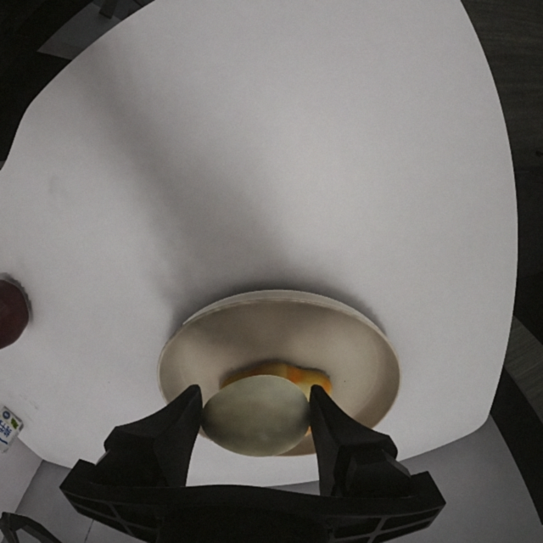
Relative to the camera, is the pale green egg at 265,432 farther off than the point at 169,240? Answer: nope
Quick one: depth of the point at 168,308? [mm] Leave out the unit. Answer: 215
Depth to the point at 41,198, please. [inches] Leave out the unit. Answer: 7.0
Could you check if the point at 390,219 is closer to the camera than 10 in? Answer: yep
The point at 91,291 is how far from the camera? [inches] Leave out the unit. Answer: 8.4
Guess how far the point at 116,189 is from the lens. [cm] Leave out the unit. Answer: 17.4
